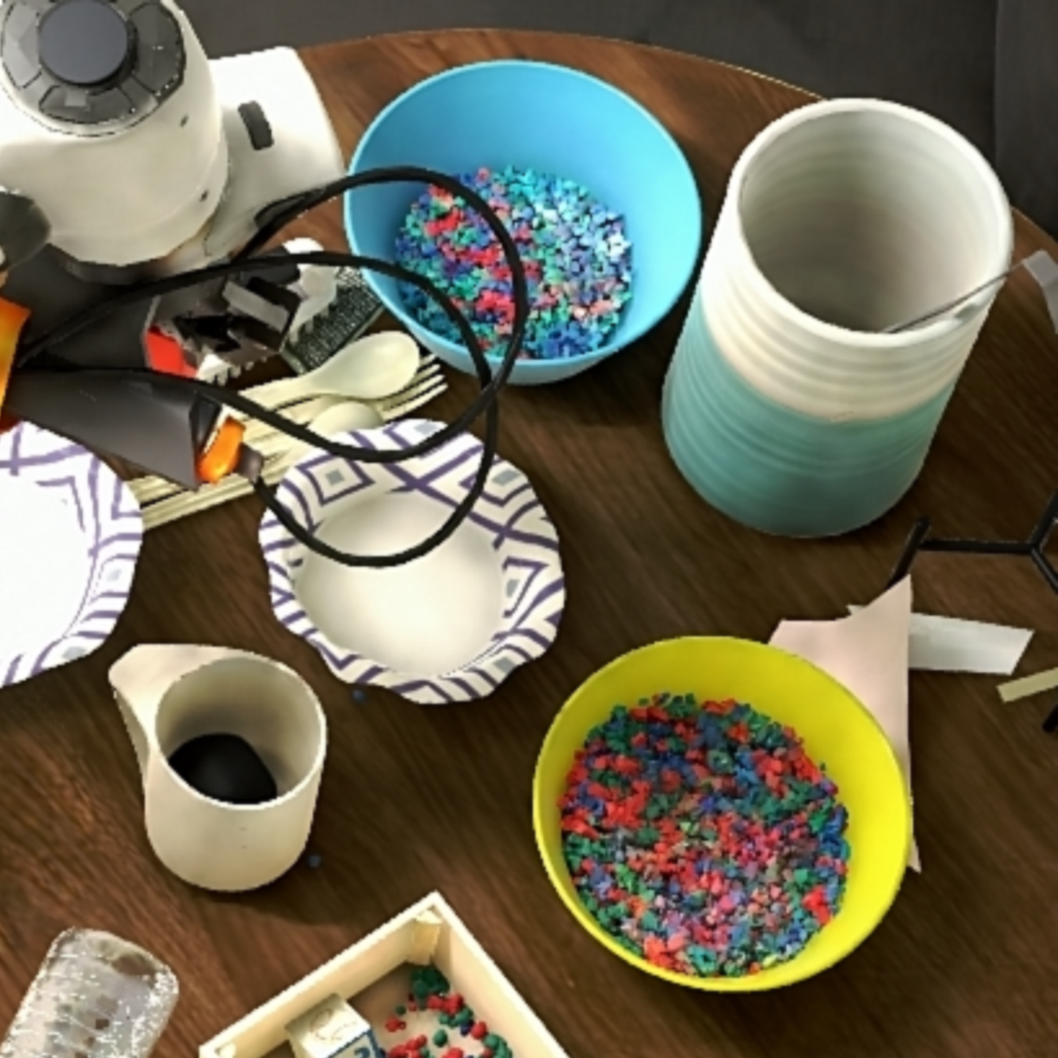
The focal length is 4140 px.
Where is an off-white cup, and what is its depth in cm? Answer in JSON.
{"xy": [249, 836], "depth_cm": 186.6}
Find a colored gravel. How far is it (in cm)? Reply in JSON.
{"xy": [679, 829], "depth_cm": 193.8}
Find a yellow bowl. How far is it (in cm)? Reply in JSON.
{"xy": [885, 790], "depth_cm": 191.1}
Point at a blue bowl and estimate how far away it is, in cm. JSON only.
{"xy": [438, 120], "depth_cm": 207.6}
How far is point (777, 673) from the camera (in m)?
1.94
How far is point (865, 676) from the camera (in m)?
1.98
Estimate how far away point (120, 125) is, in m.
1.53
